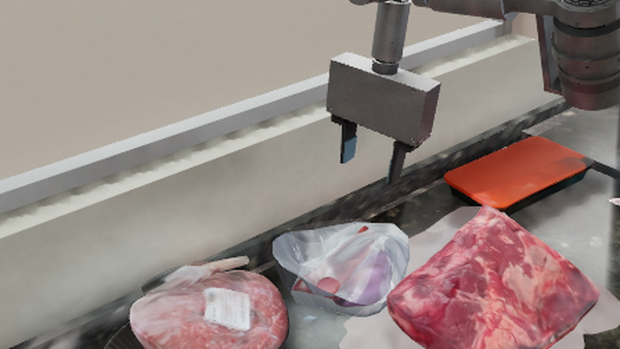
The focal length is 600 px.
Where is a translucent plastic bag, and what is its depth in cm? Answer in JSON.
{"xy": [364, 279], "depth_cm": 88.0}
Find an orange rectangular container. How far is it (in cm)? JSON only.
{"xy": [569, 183], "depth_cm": 113.2}
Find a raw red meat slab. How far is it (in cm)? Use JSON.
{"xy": [460, 308], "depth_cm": 78.9}
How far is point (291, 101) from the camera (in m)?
1.03
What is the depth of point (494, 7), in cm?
62.0
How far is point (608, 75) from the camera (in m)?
0.61
